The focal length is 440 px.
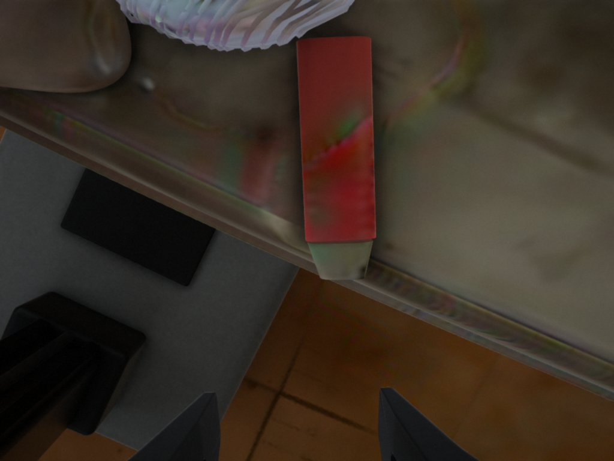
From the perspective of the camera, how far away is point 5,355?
0.48 m

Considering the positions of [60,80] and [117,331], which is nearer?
[60,80]

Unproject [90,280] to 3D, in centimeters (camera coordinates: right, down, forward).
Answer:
(-31.5, 7.3, 64.4)

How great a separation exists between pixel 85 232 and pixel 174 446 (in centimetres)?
62.6

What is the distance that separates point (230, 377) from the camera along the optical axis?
673 mm

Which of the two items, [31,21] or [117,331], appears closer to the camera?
[31,21]

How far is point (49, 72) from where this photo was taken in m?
0.14

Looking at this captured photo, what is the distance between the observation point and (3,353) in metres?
0.47

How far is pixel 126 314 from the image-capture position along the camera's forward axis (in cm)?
65.2

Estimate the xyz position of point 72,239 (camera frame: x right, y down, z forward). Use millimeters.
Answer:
(-337, 13, 636)

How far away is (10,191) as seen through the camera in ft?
2.05

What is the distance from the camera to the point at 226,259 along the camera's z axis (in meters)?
0.65

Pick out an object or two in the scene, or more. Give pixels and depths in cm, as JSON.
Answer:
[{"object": "red rectangular block", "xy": [333, 76], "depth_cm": 14.5}]

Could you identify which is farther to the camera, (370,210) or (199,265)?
(199,265)

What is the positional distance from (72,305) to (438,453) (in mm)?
665

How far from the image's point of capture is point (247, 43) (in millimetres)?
126

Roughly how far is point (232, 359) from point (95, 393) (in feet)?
0.62

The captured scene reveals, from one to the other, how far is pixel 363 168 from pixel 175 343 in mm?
585
